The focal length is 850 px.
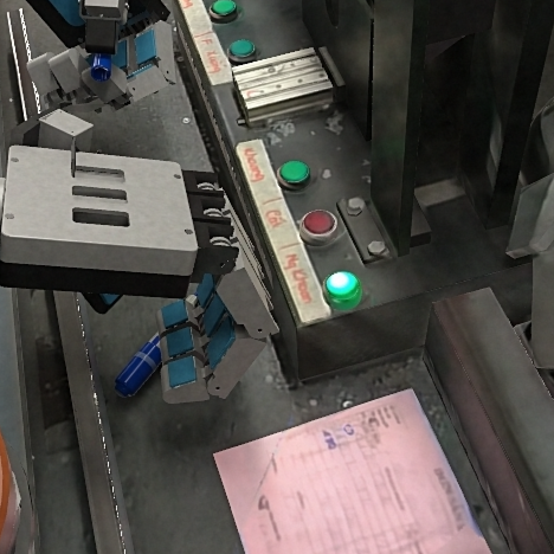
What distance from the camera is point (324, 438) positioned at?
2.179 feet

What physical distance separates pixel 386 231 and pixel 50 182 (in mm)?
279

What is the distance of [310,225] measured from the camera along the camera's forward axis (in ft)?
2.19

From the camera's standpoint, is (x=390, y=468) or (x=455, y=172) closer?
(x=390, y=468)

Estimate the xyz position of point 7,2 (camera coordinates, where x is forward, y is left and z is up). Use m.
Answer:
(1.011, 0.334, 0.339)

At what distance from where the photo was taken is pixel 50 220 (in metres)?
0.48

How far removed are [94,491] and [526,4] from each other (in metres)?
0.43

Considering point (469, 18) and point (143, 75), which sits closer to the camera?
point (469, 18)

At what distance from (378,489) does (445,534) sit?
55mm

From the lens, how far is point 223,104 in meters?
0.77

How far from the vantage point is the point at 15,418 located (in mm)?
666

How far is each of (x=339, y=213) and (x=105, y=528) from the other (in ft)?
0.98

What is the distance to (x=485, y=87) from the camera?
59.4cm

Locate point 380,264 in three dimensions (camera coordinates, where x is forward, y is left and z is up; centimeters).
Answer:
(66.1, -7.9, 1.0)

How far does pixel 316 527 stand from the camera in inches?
24.70

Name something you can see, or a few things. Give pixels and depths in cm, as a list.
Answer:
- silver rectangular block (283, 79): 75.0 cm
- grey strip (83, 373): 65.3 cm

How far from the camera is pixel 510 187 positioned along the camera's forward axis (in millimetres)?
637

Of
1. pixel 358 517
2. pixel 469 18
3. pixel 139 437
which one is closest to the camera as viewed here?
pixel 469 18
